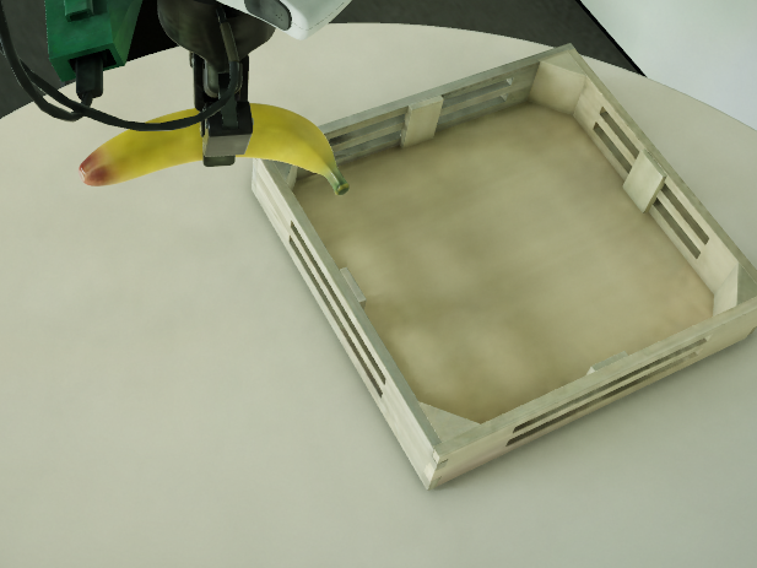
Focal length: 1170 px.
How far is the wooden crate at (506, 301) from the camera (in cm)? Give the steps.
Physical size ≈ 28.8 cm
Edges: (437, 87), (598, 408)
Apparent size = sqrt((598 - 437)^2 + (408 - 87)^2) = 359 px
Depth = focal length * physical size / apparent size = 1170 * 28.8 / 359 = 93.9 cm
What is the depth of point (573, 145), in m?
1.00
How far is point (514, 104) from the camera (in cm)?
101.6
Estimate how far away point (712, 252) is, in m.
0.91
